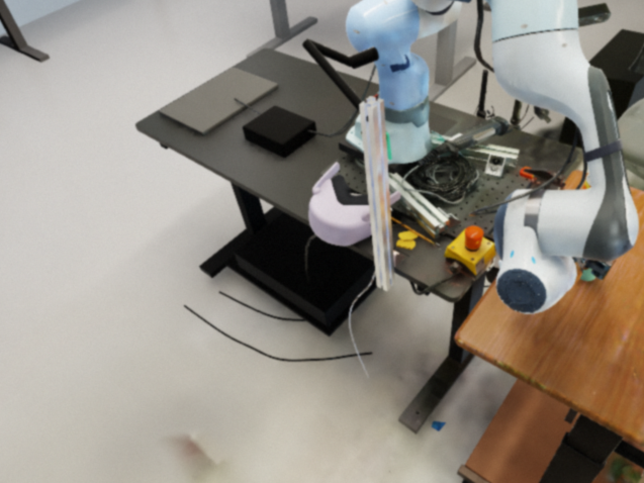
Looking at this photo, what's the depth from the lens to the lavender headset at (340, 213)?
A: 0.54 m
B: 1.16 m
B
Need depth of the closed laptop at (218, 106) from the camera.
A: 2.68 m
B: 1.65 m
B
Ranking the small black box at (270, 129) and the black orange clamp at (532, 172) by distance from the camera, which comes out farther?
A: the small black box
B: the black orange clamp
A
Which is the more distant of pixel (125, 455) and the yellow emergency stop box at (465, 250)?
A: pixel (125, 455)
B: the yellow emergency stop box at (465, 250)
A
